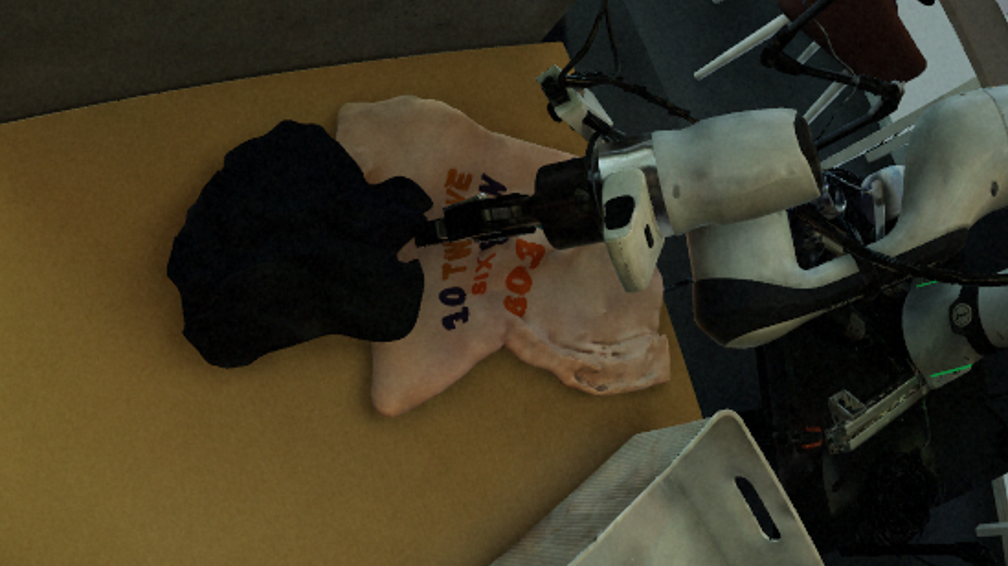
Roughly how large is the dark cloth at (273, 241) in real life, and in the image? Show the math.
True span ≈ 23.6 cm
Endpoints: (169, 259), (425, 215)
Span in the image = √((425 − 169)² + (259 − 215)²) = 260 px
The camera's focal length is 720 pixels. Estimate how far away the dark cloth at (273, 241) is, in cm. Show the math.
Depth = focal length × true span / span in the image = 720 × 23.6 / 260 = 65.4 cm
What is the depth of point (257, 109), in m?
0.78
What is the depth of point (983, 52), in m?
1.52
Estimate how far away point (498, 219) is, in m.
0.58
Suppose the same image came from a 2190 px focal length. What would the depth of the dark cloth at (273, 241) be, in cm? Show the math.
Depth = focal length × true span / span in the image = 2190 × 23.6 / 260 = 198.8 cm
